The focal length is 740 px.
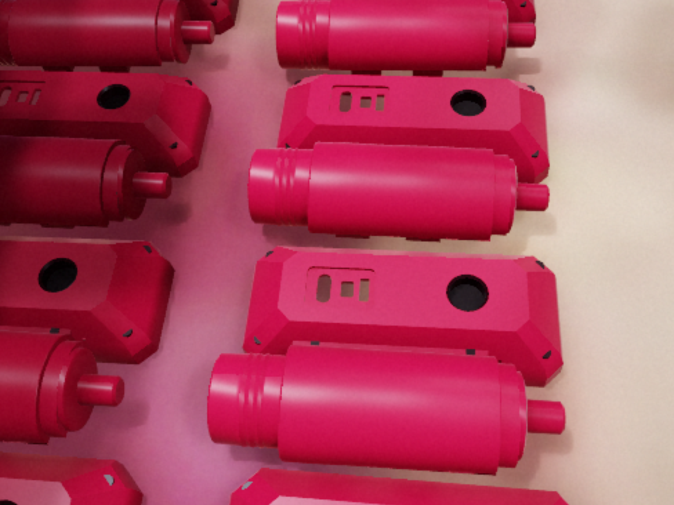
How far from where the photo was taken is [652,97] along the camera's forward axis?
0.875ft

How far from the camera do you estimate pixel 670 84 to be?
26.9 cm

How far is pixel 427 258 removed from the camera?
215mm

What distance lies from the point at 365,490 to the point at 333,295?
0.054m

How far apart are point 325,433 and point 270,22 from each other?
180 mm

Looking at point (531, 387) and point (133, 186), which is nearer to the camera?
point (531, 387)

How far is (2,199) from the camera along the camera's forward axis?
0.766 feet

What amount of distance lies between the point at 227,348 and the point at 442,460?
0.076 m

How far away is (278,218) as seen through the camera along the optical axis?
0.762 ft

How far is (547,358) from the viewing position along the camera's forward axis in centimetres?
20.6

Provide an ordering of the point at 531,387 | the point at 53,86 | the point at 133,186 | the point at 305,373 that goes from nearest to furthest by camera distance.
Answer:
the point at 305,373
the point at 531,387
the point at 133,186
the point at 53,86

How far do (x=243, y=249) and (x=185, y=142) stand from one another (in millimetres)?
44

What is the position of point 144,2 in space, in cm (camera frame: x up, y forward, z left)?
(9.2, 26.9, 7.1)

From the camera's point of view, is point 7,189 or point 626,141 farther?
point 626,141

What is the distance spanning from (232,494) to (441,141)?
0.127 metres

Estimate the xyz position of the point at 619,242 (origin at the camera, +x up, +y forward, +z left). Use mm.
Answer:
(3, 237, -91)

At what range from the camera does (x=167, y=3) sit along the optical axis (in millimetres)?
271

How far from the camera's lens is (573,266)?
23.4 cm

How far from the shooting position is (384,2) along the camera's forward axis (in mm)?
262

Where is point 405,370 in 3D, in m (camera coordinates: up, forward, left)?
(-0.031, 0.192, -0.018)

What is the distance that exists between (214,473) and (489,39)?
170 mm

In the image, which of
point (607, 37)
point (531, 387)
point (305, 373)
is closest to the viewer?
point (305, 373)

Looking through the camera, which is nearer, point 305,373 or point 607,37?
point 305,373
